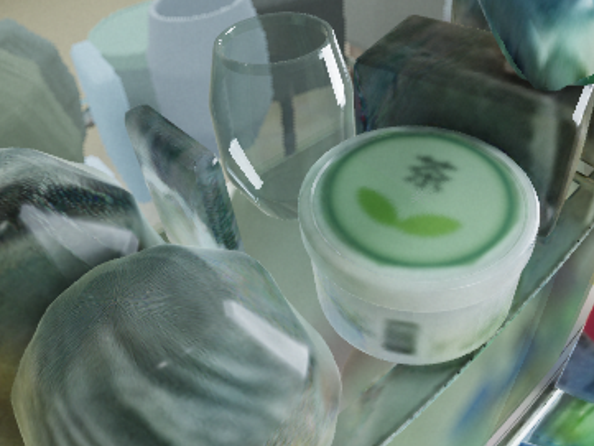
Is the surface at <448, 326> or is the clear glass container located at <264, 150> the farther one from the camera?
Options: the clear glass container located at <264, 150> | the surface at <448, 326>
the clear glass container located at <264, 150>
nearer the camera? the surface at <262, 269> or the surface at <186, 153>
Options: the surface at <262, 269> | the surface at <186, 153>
the surface at <262, 269>
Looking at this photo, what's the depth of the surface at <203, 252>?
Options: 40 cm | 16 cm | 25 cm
16 cm
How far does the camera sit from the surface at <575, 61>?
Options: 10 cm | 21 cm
21 cm
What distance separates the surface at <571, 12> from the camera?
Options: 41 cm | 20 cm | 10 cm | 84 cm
20 cm
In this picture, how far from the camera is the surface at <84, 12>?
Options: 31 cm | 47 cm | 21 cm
21 cm
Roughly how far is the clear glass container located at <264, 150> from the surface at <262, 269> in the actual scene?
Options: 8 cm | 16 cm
8 cm
